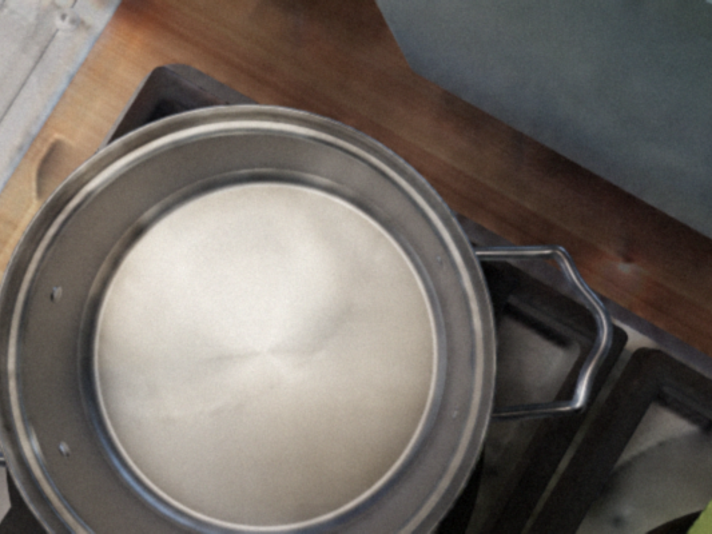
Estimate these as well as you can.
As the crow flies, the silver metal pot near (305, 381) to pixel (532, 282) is 59 mm.
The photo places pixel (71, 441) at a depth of 167 mm.
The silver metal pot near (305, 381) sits 178 mm from the camera.
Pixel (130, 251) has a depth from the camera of 183 mm.
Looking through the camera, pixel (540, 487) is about 183 mm away.
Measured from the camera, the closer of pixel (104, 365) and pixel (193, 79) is pixel (104, 365).
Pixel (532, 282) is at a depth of 188 mm.
